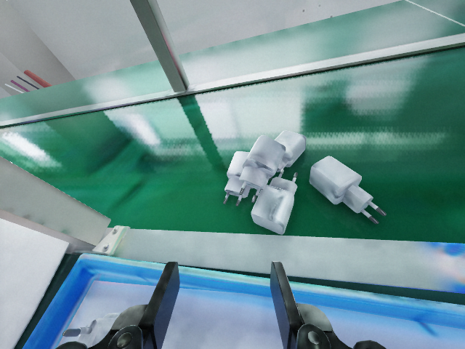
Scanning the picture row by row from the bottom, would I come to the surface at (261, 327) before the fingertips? yes
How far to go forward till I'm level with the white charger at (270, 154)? 120 millimetres
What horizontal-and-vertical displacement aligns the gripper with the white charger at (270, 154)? right: 51 millimetres, then up: 53 millimetres
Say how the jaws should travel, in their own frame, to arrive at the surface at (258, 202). right: 35 millimetres, then up: 2 millimetres, then forward: 92 millimetres
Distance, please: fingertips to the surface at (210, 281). 64 millimetres
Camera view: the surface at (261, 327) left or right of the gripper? right
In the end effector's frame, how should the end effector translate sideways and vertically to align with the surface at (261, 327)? right: 30 millimetres, then down: 74 millimetres
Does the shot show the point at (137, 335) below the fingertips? yes
